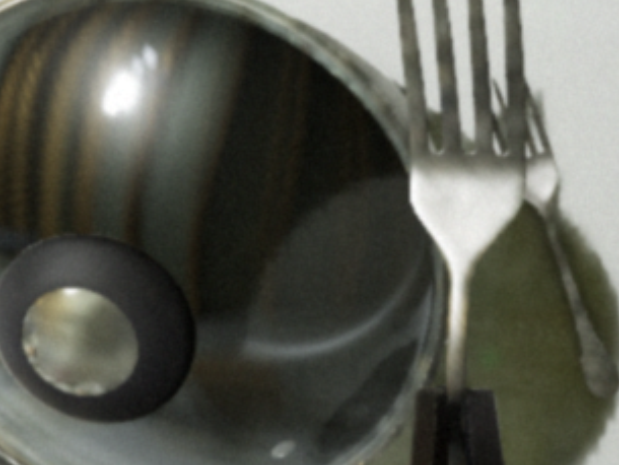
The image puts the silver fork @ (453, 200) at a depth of 14.2 cm.
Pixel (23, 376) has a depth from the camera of 20.2 cm.
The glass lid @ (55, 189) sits 22.3 cm from the camera.
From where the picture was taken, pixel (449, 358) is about 14.0 cm away.
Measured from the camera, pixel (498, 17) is 31.6 cm away.
